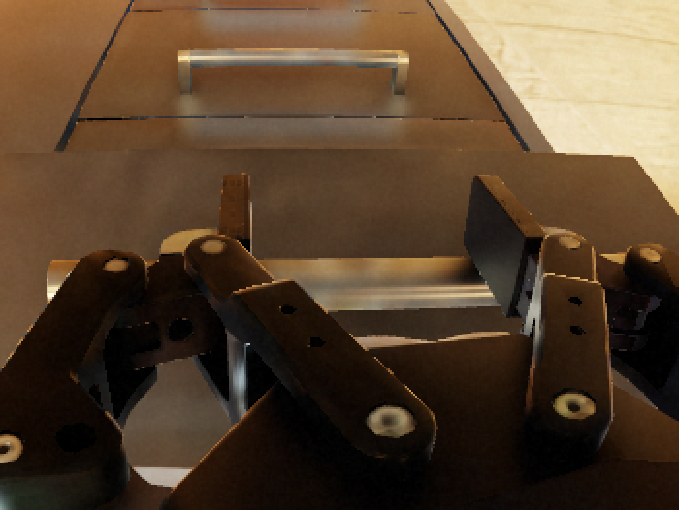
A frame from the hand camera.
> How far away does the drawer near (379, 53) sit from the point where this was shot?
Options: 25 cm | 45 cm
45 cm
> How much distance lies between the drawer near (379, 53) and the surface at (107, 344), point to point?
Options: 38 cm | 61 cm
38 cm
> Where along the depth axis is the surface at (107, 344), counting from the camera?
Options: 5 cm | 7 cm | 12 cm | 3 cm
12 cm
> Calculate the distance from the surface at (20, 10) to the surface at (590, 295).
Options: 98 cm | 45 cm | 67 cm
67 cm
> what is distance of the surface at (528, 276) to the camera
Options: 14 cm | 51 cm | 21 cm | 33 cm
14 cm
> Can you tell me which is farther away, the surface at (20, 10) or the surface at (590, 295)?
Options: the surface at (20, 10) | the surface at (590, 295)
the surface at (20, 10)
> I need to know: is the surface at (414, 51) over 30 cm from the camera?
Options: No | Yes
Yes
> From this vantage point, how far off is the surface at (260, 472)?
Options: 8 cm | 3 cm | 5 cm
8 cm
